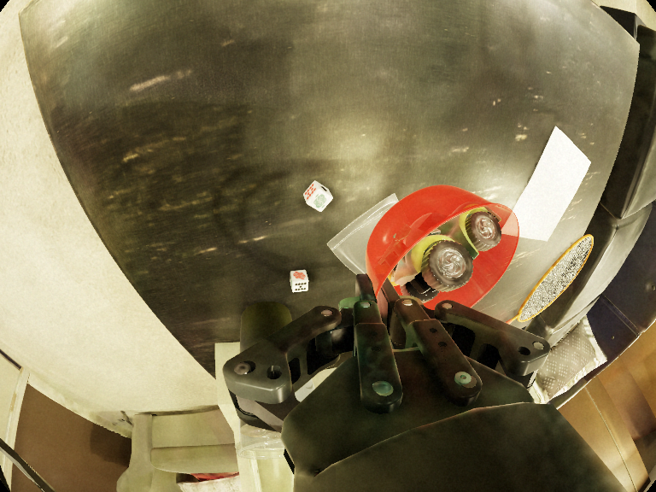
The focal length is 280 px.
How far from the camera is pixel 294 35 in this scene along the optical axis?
0.146m

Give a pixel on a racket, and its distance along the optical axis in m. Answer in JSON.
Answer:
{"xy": [582, 262], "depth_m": 0.542}

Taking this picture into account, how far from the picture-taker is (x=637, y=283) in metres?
0.730

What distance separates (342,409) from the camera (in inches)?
2.74

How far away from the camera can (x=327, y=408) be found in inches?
2.75

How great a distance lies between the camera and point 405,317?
0.114m

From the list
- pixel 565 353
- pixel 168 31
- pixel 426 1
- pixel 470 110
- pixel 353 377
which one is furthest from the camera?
pixel 565 353

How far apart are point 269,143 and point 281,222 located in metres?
0.072

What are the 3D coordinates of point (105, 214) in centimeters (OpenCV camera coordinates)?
(-19.1, -2.7, 18.4)

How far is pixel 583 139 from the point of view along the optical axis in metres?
0.262

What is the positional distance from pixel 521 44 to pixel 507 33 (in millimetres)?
23

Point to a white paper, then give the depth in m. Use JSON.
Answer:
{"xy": [553, 167], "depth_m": 0.279}

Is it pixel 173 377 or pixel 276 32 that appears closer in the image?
pixel 276 32

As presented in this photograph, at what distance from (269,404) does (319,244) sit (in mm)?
196

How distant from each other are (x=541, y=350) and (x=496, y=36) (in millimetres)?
250

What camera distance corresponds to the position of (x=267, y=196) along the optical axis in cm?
22.0

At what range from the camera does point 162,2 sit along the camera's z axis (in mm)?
105

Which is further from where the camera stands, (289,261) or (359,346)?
(289,261)

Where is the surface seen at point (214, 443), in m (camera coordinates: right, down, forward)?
(-0.620, 1.083, 1.163)
